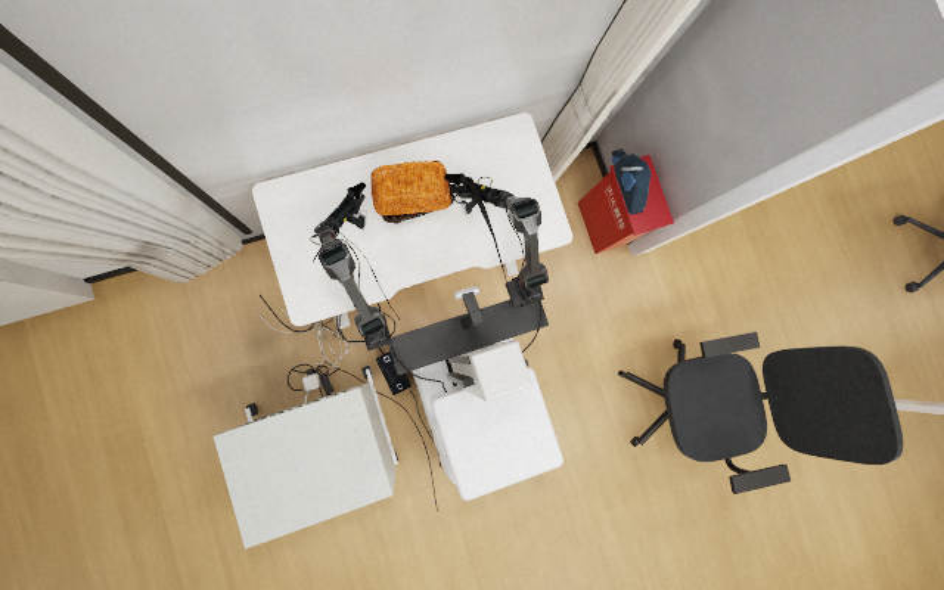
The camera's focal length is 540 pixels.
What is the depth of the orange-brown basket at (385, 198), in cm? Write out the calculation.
Physical span ≈ 19.2 cm
Edges: (406, 162), (412, 213)
Apparent span = √((412 - 406)² + (213 - 162)²) = 51 px
Distance from the camera = focal length × physical span / apparent span = 540 × 19.2 / 51 = 203.3 cm
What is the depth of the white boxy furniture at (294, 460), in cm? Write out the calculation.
Physical span ≈ 74.1 cm
Edges: (227, 483), (387, 430)
Apparent span = √((387 - 227)² + (483 - 430)²) = 169 px
Distance from the camera = focal length × physical span / apparent span = 540 × 74.1 / 169 = 236.8 cm
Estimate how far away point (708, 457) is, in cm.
250.4
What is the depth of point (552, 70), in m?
2.043
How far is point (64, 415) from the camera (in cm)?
264.7
